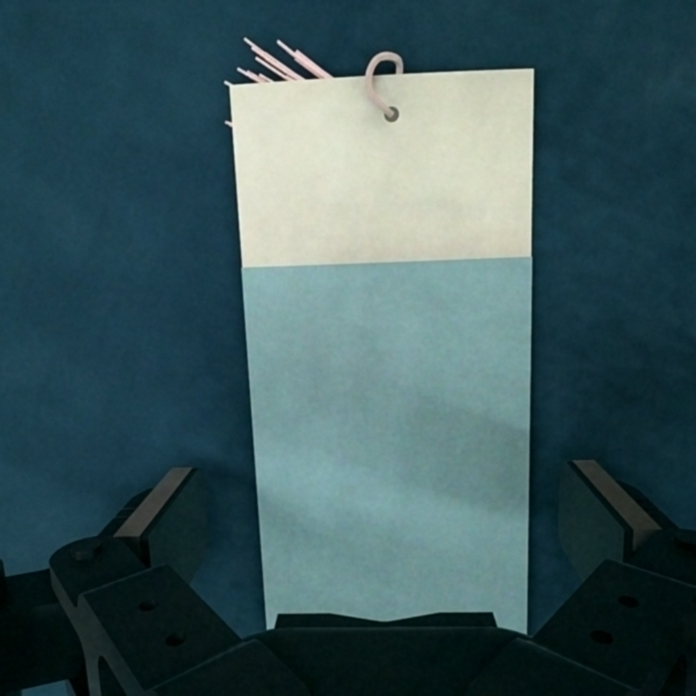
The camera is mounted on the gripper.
> L/R offset to the spot at column 67, row 100 from the tips?
(A) right by 7 cm
(B) left by 7 cm
B
> For the fingers to point straight at the spot at column 152, row 17, how much horizontal and vertical travel is needed?
(A) left by 5 cm, down by 11 cm
(B) left by 5 cm, up by 11 cm
(C) right by 5 cm, down by 11 cm
(D) right by 5 cm, up by 11 cm
B
> L/R offset to the spot at column 5, row 142 from the tips?
(A) left by 9 cm
(B) right by 9 cm
A
> Give me the depth of the spot at column 5, row 142.
(A) 30 cm
(B) 15 cm
B
